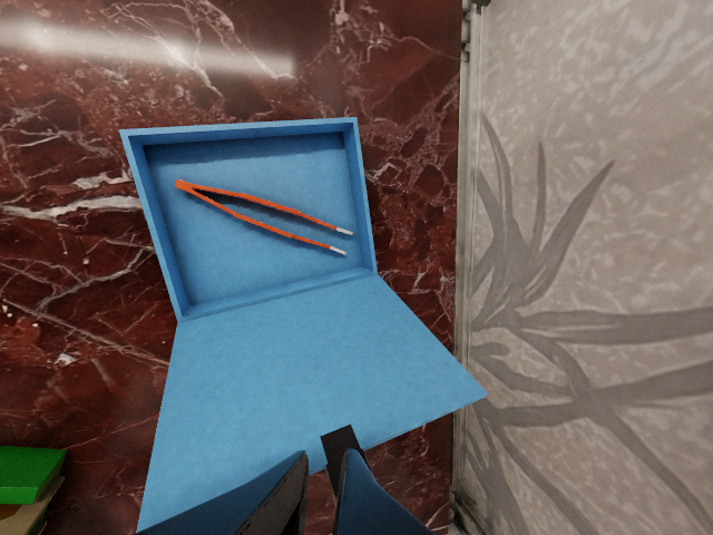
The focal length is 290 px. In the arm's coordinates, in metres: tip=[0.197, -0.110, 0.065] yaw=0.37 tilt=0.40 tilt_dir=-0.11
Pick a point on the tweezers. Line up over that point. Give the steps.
Tweezers: at (183, 187)
Spot straight below the gripper: (280, 324)
Gap right in the picture ≈ -0.060 m
Gap up in the picture ≈ 0.099 m
Picture right, in the arm's axes = (cos(yaw), sin(yaw)) = (cos(0.37), sin(0.37)) = (0.932, 0.362)
Picture up, in the arm's axes = (-sin(yaw), cos(yaw)) = (-0.362, 0.932)
Move = gap right × picture right + gap up × picture up = -0.060 × (0.932, 0.362) + 0.099 × (-0.362, 0.932) = (-0.092, 0.071) m
New position = tip + move = (0.197, -0.110) + (-0.092, 0.071) = (0.105, -0.039) m
Length of the move = √((-0.092)² + 0.071²) = 0.116 m
Already lined up (within 0.02 m)? 0.116 ≥ 0.02, so no
